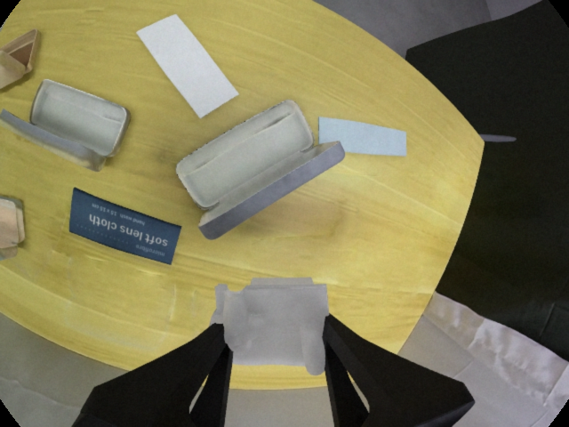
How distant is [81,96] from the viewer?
0.184 m

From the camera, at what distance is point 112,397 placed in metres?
0.029

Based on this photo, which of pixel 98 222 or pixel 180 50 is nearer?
pixel 180 50

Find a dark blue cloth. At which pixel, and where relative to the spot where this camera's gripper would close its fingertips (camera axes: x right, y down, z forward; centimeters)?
(142,227), offset (-16.8, -3.6, 14.3)

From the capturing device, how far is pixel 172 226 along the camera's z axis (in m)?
0.259

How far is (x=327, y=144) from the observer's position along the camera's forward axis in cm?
24.1

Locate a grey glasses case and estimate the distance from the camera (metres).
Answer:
(208, 175), 0.257 metres

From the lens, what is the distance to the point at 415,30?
3.360 ft

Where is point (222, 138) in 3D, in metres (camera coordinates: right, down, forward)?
(-0.070, -0.085, 0.248)

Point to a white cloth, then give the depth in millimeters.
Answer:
[285, 320], 96 millimeters

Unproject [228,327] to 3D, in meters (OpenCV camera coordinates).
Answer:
(-0.022, 0.044, 0.081)

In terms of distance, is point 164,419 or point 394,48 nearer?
point 164,419

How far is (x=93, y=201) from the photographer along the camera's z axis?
0.723ft

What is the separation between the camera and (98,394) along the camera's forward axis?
1.10 inches

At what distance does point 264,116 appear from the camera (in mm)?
257

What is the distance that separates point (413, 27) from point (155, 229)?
176.1 centimetres

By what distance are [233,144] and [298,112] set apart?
0.277ft

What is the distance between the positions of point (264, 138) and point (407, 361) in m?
0.257
